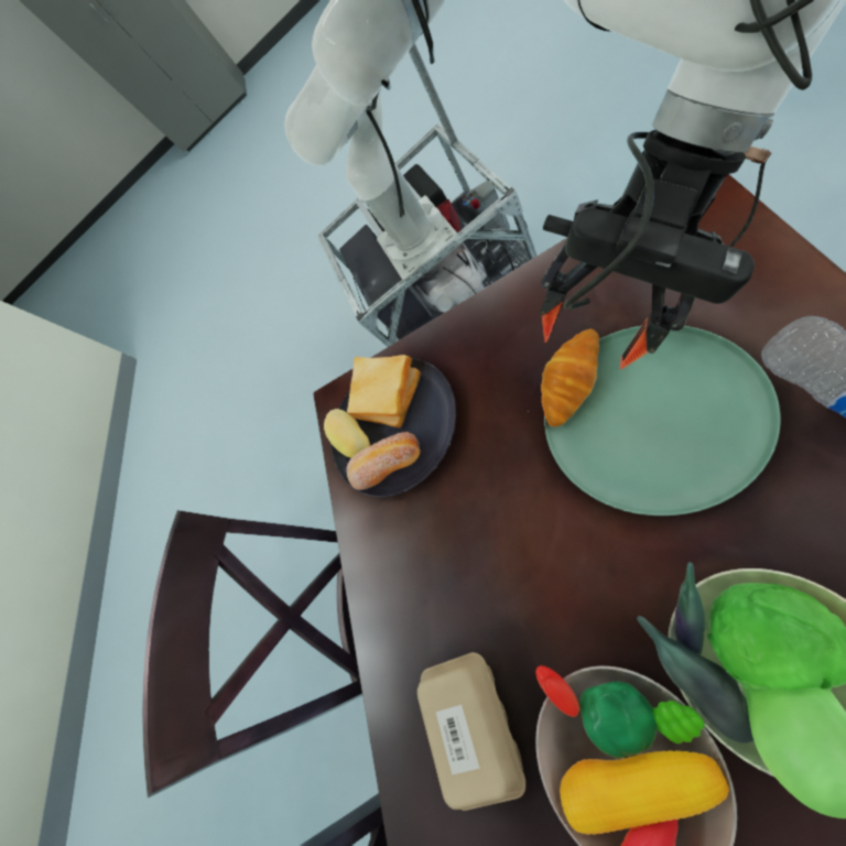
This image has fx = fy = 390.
The object referred to as the croissant at [576, 383] is roughly 13 cm long.
A gripper closing on the beige box-shaped container at [455, 701] needs an opening of about 10 cm.
Between the yellow toy food at [615, 782] and the croissant at [576, 383], the object deeper in the scene is the croissant.
Seen from the camera, the beige box-shaped container at [455, 701] lies at a depth of 46 cm.
Width-wise, the croissant at [576, 383] comes in at 7 cm.
